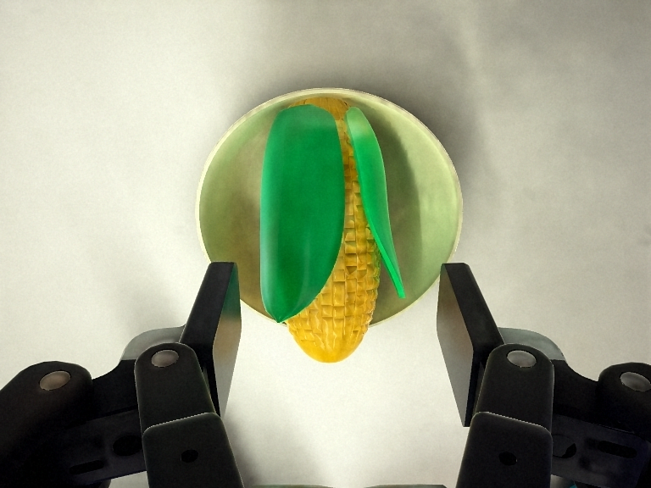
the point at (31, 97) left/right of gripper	left
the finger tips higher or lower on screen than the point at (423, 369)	higher
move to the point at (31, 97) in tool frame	left 10.4 cm / up 3.5 cm / forward 6.8 cm
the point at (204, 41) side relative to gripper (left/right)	left
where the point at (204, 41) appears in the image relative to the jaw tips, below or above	above
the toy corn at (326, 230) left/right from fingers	left 0.3 cm
